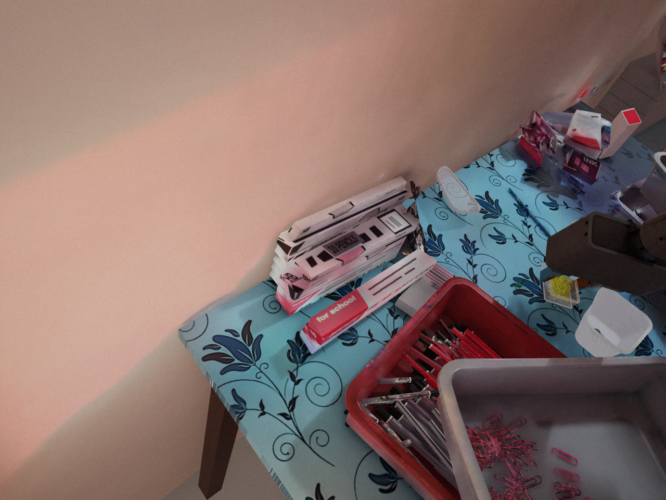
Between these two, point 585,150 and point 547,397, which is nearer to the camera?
point 547,397

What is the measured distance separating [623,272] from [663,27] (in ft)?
3.18

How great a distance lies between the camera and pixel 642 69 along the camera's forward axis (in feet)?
4.09

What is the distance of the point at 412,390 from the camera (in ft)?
1.86

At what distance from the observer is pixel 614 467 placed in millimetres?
508

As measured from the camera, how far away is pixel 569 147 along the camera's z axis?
3.456 ft

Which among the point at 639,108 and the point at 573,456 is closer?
the point at 573,456

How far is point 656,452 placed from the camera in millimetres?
533

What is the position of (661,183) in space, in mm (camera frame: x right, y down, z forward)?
(557, -112, 819)

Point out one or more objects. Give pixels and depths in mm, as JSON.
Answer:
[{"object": "grey tray", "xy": [589, 410], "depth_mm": 546}, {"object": "white plastic container", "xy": [619, 326], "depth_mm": 730}, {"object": "pencil box", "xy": [337, 311], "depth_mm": 576}]

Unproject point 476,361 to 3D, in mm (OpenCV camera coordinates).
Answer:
(142, 110, 477)

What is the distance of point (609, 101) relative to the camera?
4.373ft

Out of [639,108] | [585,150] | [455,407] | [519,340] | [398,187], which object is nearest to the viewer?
[455,407]

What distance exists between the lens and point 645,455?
0.53 metres

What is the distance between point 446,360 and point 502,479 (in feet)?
0.52

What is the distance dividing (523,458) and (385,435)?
0.470 feet

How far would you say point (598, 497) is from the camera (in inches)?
18.97

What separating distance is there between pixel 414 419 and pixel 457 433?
0.12m
